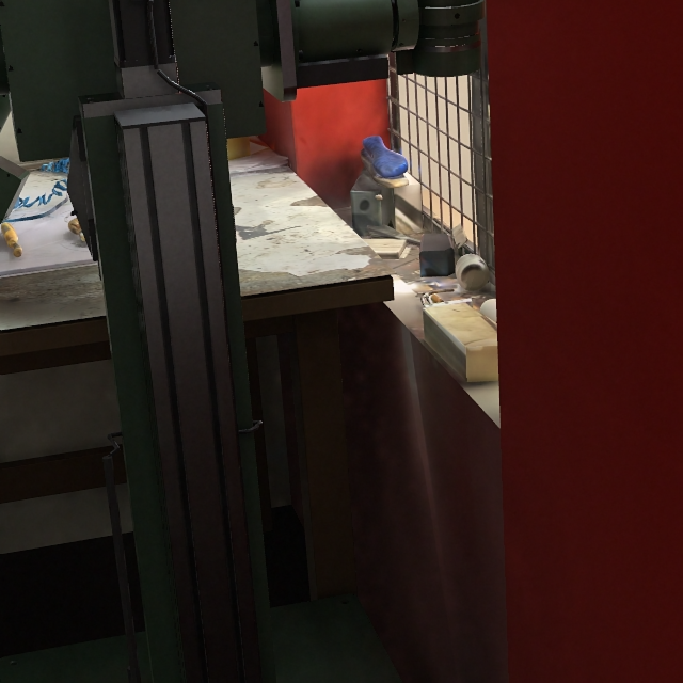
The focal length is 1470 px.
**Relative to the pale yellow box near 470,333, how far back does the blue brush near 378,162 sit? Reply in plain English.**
The range offset of the blue brush near 378,162 beyond the pale yellow box near 470,333 is 0.54m.

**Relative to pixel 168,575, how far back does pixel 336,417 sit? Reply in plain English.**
The range offset of pixel 336,417 beyond pixel 168,575 is 0.42m.

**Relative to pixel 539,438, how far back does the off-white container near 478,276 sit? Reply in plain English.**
The range offset of the off-white container near 478,276 beyond pixel 539,438 is 0.54m.

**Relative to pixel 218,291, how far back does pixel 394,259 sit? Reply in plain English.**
The range offset of pixel 394,259 beyond pixel 218,291 is 0.71m.

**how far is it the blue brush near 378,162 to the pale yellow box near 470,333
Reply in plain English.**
From the blue brush near 378,162 to the pale yellow box near 470,333 it is 0.61m.

